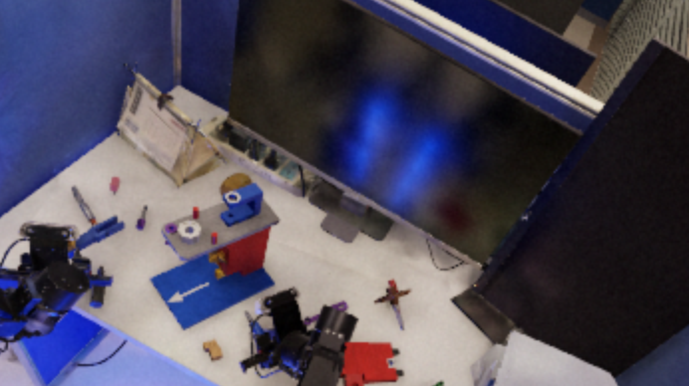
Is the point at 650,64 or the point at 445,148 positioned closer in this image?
the point at 650,64

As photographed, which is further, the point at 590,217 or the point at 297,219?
the point at 297,219

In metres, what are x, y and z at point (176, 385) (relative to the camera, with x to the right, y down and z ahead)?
(-0.509, 0.603, 1.611)

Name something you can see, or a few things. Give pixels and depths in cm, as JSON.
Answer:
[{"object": "large black monitor", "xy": [337, 118], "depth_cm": 101.7}]

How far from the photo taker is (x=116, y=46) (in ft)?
3.730

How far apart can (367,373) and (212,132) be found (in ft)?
2.165

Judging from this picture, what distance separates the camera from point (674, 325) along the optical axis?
0.857 meters

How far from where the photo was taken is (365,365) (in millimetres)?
973

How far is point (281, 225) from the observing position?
1.181 m

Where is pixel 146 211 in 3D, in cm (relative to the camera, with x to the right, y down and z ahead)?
(-39.6, 5.0, 112.6)

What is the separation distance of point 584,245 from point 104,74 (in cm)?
98.5

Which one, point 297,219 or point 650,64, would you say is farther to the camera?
point 297,219

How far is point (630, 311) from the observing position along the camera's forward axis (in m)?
0.903

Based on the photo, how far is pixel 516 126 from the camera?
0.846 m

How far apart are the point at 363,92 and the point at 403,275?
1.396ft

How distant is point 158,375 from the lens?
162.1 cm

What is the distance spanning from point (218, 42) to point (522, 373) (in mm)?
956

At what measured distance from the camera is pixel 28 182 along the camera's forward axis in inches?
42.41
